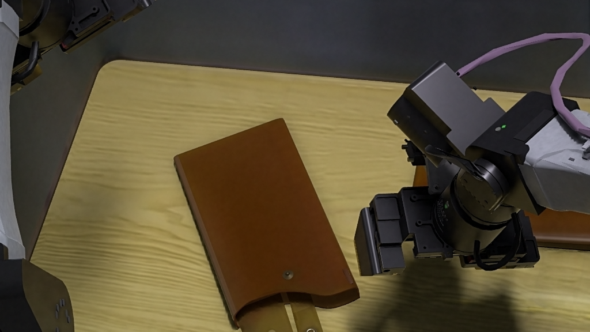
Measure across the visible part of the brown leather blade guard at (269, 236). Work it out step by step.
Real span ≈ 11.8 cm
Edge pixels: (210, 258), (326, 215)
Span in the image = √((326 − 210)² + (258 − 215)²) = 124 px
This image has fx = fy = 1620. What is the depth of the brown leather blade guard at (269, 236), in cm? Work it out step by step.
Depth = focal length × real span ÷ span in the image = 1620 × 11.8 ÷ 124 = 154.2 cm
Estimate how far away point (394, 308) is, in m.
1.505
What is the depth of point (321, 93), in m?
1.667
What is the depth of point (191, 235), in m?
1.587
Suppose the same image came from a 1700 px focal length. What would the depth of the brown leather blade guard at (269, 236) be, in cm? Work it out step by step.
Depth = focal length × real span ÷ span in the image = 1700 × 11.8 ÷ 124 = 161.8 cm
